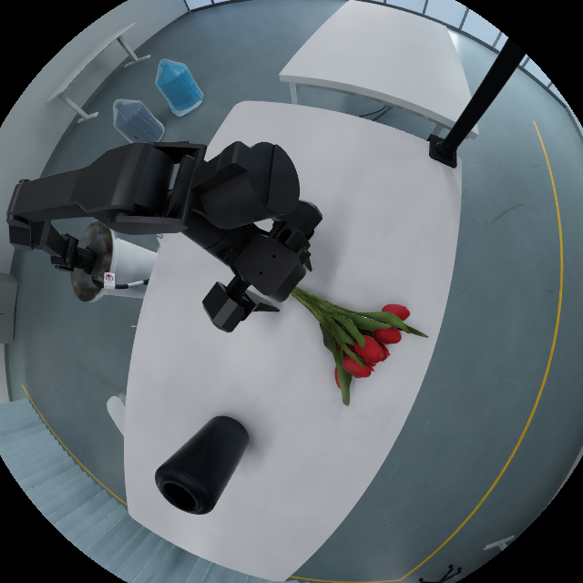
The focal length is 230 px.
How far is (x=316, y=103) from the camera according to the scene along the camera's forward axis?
1.254 metres

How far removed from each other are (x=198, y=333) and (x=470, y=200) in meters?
1.636

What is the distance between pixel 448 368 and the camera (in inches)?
40.54

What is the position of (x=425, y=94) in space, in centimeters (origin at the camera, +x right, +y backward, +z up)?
(38.9, -40.9, 57.0)

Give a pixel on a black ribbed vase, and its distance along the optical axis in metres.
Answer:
(184,475), 0.201 metres

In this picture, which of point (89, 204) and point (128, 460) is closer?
point (89, 204)

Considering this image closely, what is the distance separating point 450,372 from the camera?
1026mm

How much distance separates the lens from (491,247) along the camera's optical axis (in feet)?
3.452

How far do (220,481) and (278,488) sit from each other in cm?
21.8

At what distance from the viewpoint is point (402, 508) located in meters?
0.948

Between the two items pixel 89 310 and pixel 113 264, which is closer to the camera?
pixel 113 264

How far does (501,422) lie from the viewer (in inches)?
36.63

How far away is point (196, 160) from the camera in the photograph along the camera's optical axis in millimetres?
153

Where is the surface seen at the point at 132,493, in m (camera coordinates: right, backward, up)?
(-0.498, -0.395, -0.632)

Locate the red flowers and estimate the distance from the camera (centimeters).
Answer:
(359,347), 31.4 centimeters

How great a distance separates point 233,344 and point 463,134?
622 mm

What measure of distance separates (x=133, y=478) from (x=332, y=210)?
87.9cm

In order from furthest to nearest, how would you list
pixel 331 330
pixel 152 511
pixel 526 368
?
pixel 526 368
pixel 152 511
pixel 331 330

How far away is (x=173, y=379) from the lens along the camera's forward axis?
16.06 inches
